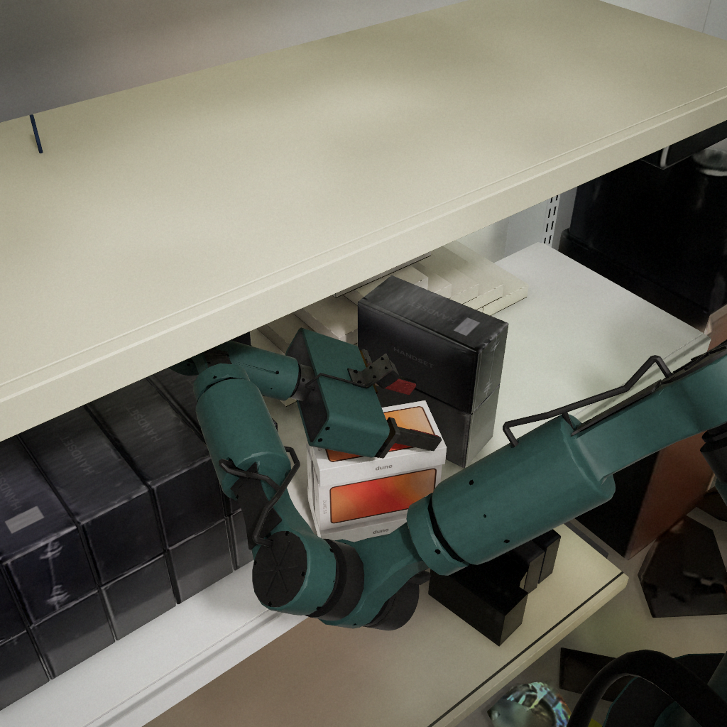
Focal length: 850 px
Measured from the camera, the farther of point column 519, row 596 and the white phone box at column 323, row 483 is point column 519, row 596.
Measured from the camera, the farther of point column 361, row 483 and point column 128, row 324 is point column 361, row 483.
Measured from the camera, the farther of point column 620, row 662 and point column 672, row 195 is point column 672, row 195.
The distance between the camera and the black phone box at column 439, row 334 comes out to 102.0 centimetres.
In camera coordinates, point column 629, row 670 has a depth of 107.1 centimetres.
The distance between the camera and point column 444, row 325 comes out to 103.4 centimetres.
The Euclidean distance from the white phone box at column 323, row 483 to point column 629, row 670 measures 47.5 centimetres.
